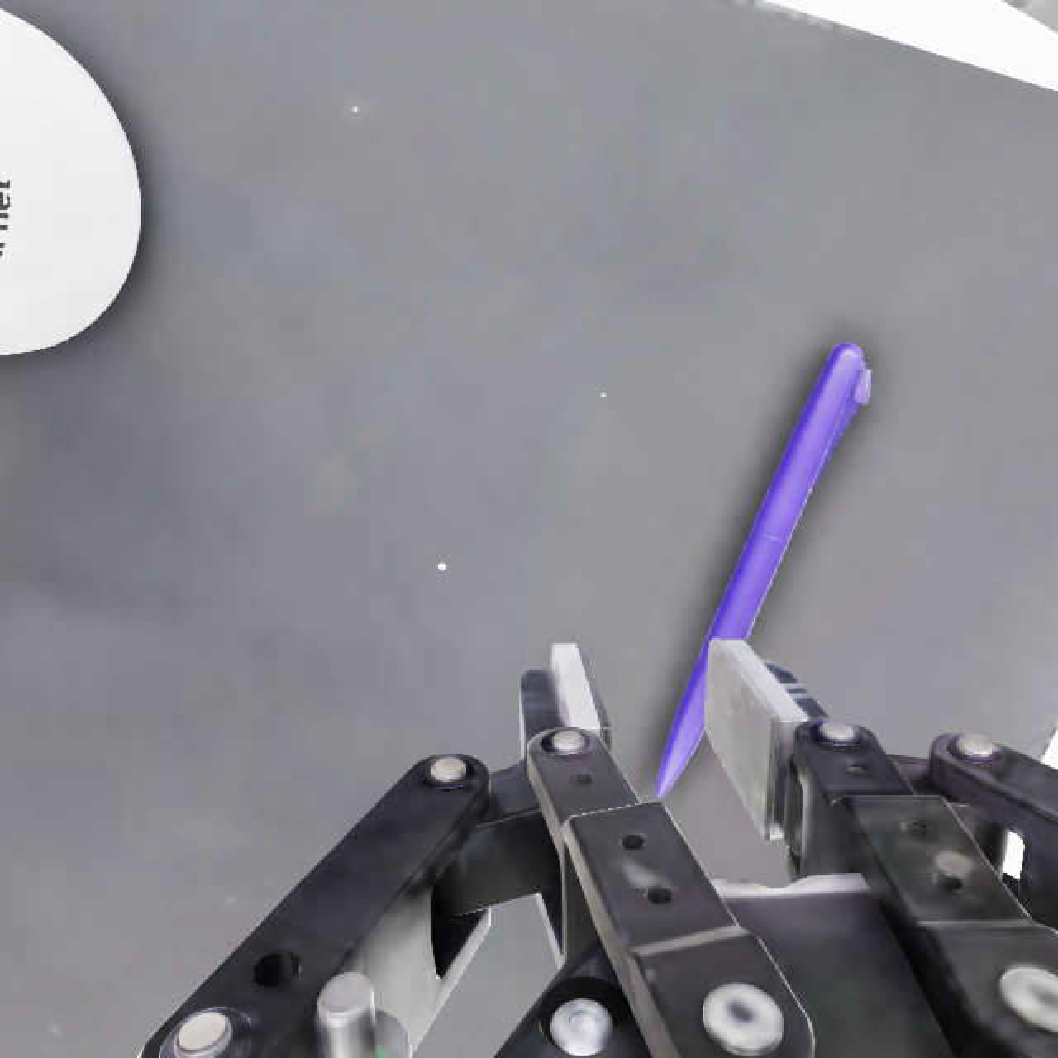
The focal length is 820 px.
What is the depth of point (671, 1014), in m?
0.068
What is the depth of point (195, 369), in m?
0.218
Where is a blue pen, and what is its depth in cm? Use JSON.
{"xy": [845, 362], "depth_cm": 20.8}
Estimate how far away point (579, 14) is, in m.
0.194
